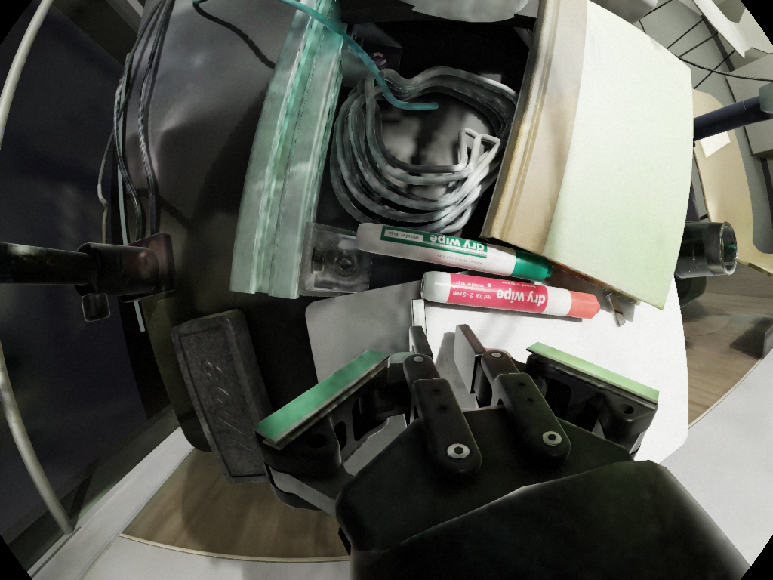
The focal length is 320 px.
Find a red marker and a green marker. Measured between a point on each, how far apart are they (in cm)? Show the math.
Red marker: at (540, 303), depth ≈ 17.0 cm
Green marker: at (417, 251), depth ≈ 17.4 cm
Gap across the image ≈ 7.9 cm
Depth gap = 17.4 - 17.0 = 0.4 cm
Straight-line distance = sqrt(gap across the image^2 + depth gap^2) = sqrt(7.9^2 + 0.4^2) = 7.9 cm
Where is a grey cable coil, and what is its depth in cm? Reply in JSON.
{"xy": [433, 78], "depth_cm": 19.4}
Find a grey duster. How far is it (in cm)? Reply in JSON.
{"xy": [207, 374], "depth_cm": 18.2}
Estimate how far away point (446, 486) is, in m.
0.06
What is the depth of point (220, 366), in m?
0.18
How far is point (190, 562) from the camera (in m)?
0.28
